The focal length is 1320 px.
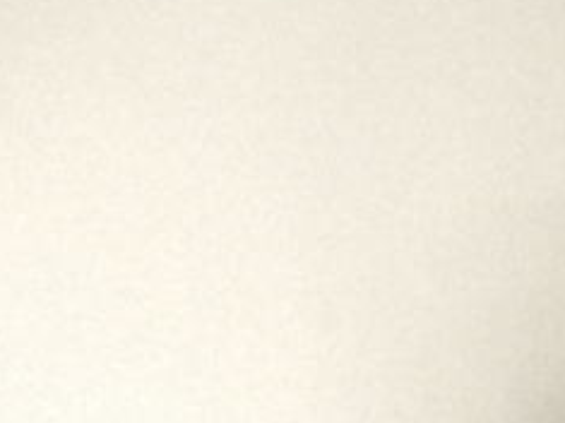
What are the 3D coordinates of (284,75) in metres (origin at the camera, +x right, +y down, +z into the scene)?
(0.001, -0.041, 0.399)

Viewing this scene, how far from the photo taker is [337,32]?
1.328ft

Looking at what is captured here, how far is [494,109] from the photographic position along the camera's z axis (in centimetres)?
38.9

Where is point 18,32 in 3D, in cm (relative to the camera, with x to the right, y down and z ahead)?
(-8.0, -5.4, 41.2)

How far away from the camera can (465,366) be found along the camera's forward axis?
354 mm

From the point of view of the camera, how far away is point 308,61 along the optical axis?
0.401m

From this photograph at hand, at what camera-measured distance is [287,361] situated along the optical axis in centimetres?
35.9

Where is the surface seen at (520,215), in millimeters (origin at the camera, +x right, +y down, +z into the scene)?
(68, 1, 373)

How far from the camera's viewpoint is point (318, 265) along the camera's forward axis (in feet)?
1.216

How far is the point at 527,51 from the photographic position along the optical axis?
39.7 centimetres

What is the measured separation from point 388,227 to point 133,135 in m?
0.081

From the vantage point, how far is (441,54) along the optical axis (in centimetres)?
39.9

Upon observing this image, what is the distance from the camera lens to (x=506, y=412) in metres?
0.348
